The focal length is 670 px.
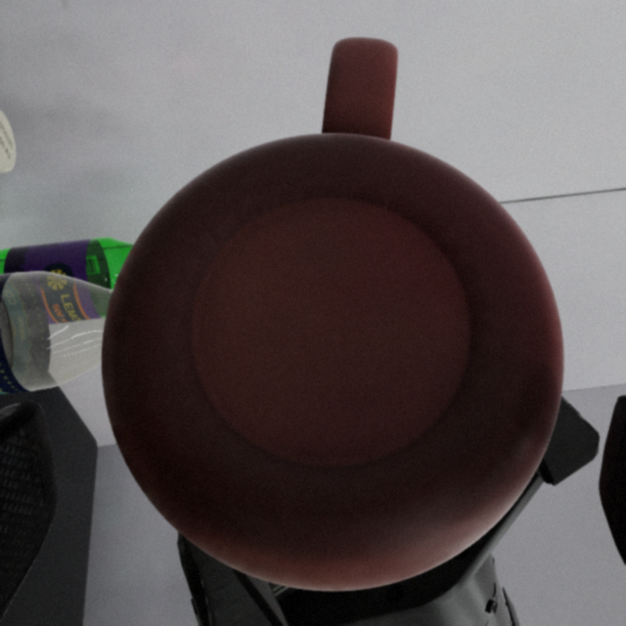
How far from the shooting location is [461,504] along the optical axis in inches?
4.37

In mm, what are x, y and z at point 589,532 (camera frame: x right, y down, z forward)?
(359, 285, 874)

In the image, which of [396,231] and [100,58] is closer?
[396,231]

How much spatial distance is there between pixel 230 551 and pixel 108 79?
1.553 feet

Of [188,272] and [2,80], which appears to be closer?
[188,272]

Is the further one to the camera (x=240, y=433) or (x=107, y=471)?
(x=107, y=471)

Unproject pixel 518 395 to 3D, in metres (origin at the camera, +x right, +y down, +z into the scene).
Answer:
(0.035, 0.014, 0.114)

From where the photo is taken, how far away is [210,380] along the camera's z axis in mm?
118

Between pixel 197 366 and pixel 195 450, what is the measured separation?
15 mm

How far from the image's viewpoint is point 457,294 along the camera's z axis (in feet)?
0.397

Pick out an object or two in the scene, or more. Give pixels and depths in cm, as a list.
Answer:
- red cup [246,342]: 12.0 cm

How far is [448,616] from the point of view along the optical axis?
22.9 cm

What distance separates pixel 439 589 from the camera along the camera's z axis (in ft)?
0.704

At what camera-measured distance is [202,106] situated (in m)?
0.538

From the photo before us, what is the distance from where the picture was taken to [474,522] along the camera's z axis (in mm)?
114

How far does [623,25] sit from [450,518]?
1.727 ft

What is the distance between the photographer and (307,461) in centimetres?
11.3

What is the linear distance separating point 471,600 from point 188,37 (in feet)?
1.380
